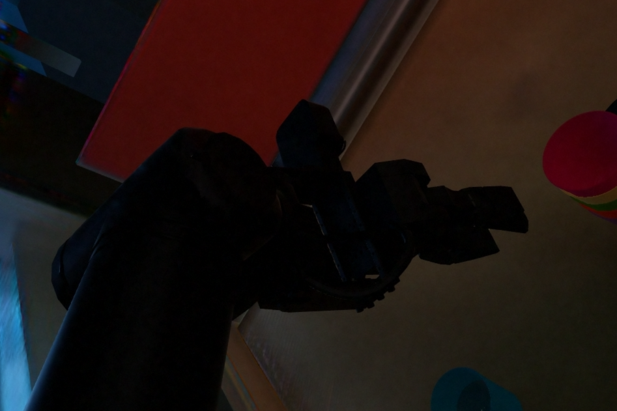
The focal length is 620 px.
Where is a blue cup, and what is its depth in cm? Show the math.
Location: (460, 392)
Endpoints: (430, 404), (521, 404)
Span in pixels = 521 - 430 = 91 px
Actual span ~ 9.9 cm
Depth = focal length * actual span / span in pixels = 620 * 9.9 / 91 = 67.5 cm
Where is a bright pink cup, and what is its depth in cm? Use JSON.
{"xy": [573, 152], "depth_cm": 59.3}
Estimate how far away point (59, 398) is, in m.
0.220
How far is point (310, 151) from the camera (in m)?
0.475
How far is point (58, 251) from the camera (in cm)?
36.5
